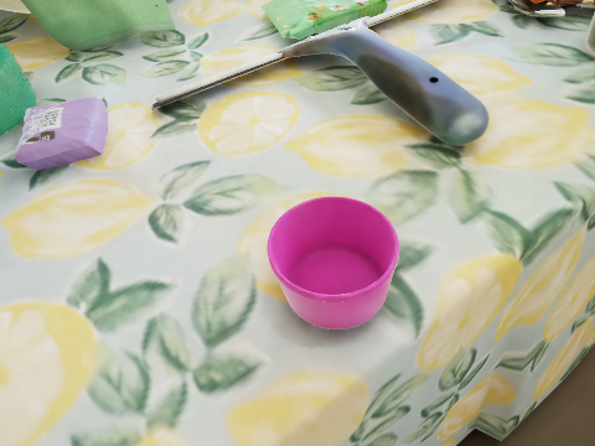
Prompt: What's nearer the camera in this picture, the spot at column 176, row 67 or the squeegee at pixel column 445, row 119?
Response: the squeegee at pixel column 445, row 119

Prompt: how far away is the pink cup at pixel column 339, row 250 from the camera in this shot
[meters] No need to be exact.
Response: roughly 0.24 metres

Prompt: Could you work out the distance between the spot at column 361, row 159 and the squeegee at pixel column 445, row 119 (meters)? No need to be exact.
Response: roughly 0.06 metres

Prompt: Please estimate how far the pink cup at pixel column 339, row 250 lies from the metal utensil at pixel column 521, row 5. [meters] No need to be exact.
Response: roughly 0.31 metres

